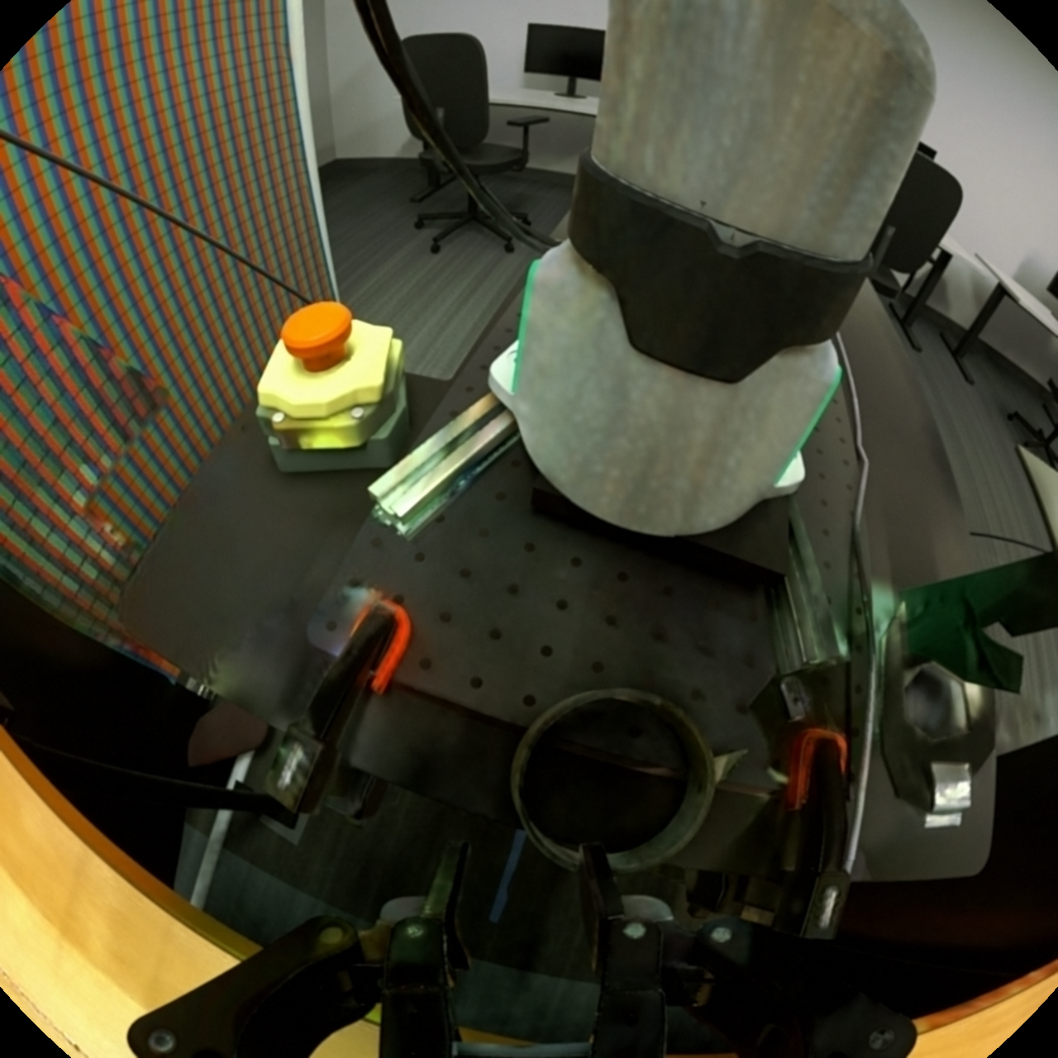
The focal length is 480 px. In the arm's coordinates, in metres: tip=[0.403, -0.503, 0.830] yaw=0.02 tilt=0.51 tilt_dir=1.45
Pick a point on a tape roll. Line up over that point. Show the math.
Tape roll: at (698, 773)
Going straight down, the gripper lands at: (495, 809)
Gap right in the picture ≈ 0.078 m
Gap up in the picture ≈ 0.028 m
Picture right, in the arm's axes = (cos(yaw), sin(yaw)) = (cos(0.02), sin(0.02)) = (1.000, 0.020)
Picture up, in the arm's axes = (-sin(yaw), cos(yaw)) = (-0.020, 1.000)
Move = gap right * picture right + gap up * picture up = 0.078 * (1.000, 0.020) + 0.028 * (-0.020, 1.000) = (0.077, 0.030) m
Goal = tip + move = (0.403, -0.503) + (0.077, 0.030) = (0.480, -0.473) m
Distance to move = sqrt(0.077^2 + 0.030^2) = 0.083 m
Lined up already (within 0.02 m)? 0.083 >= 0.02, so no
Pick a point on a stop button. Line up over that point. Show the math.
Stop button: at (337, 403)
Going straight down, the gripper lands at: (495, 809)
Gap right in the picture ≈ -0.102 m
Gap up in the picture ≈ 0.208 m
Picture right, in the arm's axes = (cos(yaw), sin(yaw)) = (cos(0.02), sin(0.02)) = (1.000, 0.020)
Picture up, in the arm's axes = (-sin(yaw), cos(yaw)) = (-0.020, 1.000)
Move = gap right * picture right + gap up * picture up = -0.102 * (1.000, 0.020) + 0.208 * (-0.020, 1.000) = (-0.106, 0.206) m
Goal = tip + move = (0.403, -0.503) + (-0.106, 0.206) = (0.297, -0.297) m
Distance to move = sqrt((-0.106)^2 + 0.206^2) = 0.232 m
Lined up already (within 0.02 m)? 0.232 >= 0.02, so no
